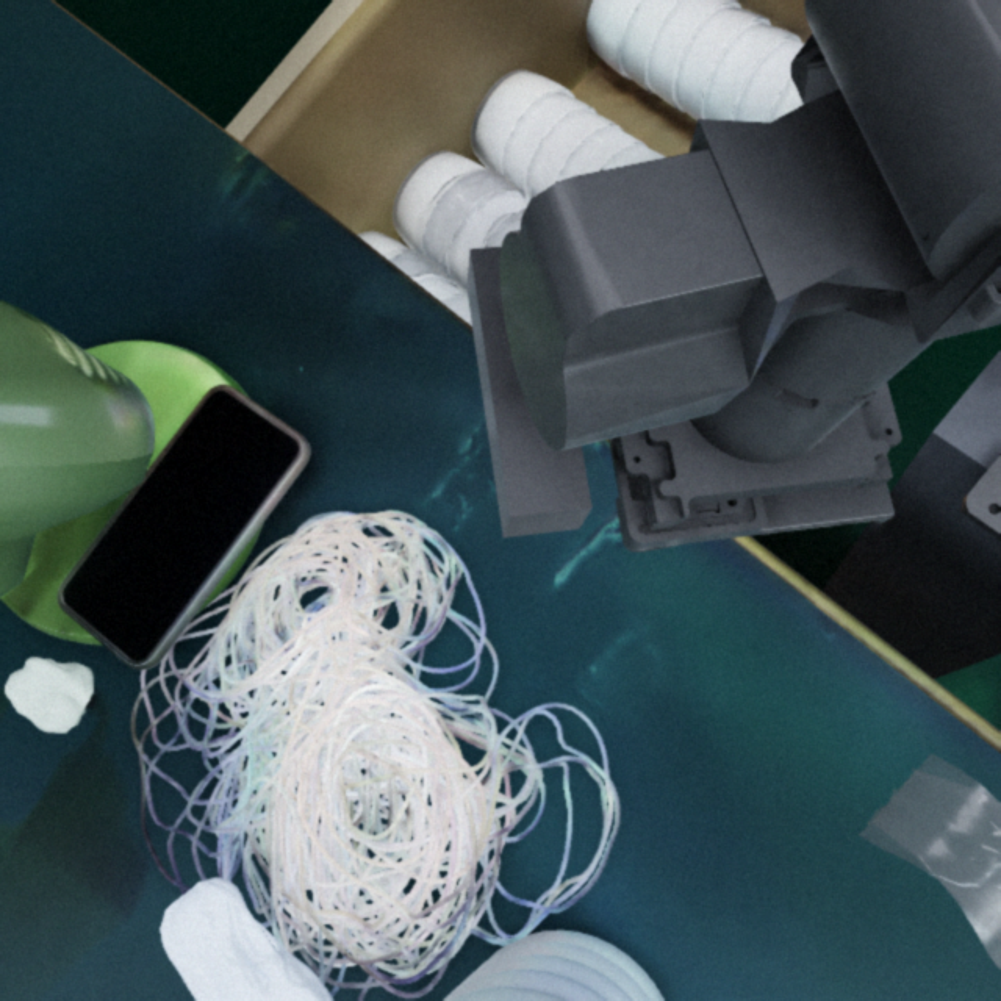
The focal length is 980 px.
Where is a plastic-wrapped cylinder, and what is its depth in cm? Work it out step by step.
Pixel: (440, 230)
Opposite edges: (426, 256), (498, 173)
Size in the image = sqrt((498 - 426)**2 + (256 - 173)**2) = 110 px
Actual size ~ 11.2 cm
Depth = focal length * actual size / size in the image = 980 * 11.2 / 110 = 99.8 cm
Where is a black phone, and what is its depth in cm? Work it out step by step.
Pixel: (168, 509)
Opposite edges: (97, 640), (268, 411)
Size in the image = sqrt((268 - 97)**2 + (640 - 411)**2) = 286 px
Actual size ~ 16.9 cm
Depth = focal length * actual size / size in the image = 980 * 16.9 / 286 = 57.9 cm
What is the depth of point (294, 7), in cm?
166.7
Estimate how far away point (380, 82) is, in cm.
89.8
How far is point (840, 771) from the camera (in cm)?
50.7
